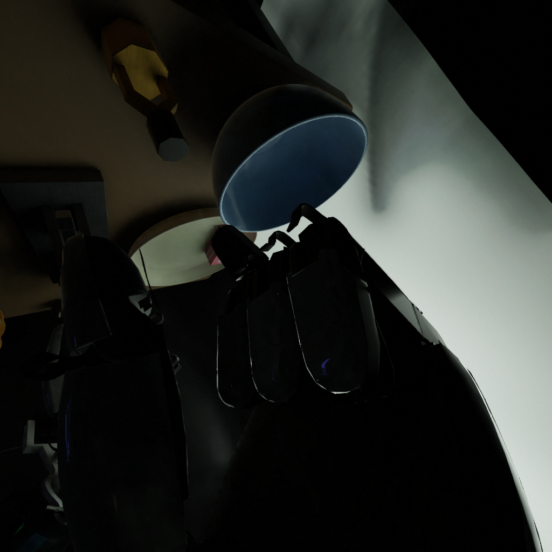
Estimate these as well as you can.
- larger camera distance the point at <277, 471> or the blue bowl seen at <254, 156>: blue bowl seen at <254, 156>
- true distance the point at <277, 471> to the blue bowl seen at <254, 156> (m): 0.277
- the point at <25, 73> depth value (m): 0.146
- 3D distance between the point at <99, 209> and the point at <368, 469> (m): 0.283
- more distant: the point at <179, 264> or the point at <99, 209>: point at <179, 264>
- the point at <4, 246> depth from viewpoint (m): 0.251
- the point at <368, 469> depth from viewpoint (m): 0.059
